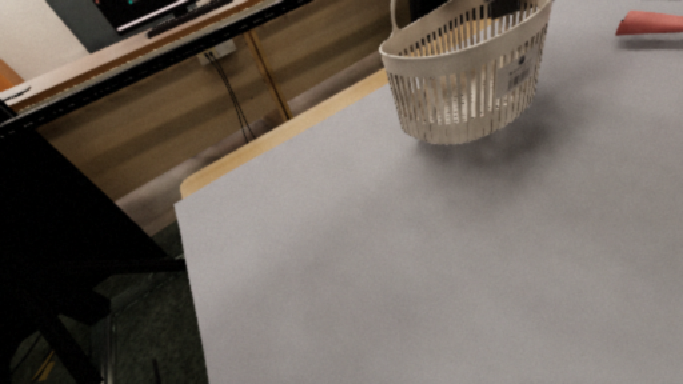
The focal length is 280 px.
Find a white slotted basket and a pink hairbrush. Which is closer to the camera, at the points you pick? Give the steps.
White slotted basket: at (519, 75), depth ~ 25.1 cm
Pink hairbrush: at (642, 22), depth ~ 36.7 cm
Compare the depths: 25.1 < 36.7
Closer to the camera: white slotted basket
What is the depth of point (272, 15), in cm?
100.6
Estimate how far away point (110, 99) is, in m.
1.18
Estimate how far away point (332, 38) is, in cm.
160.4
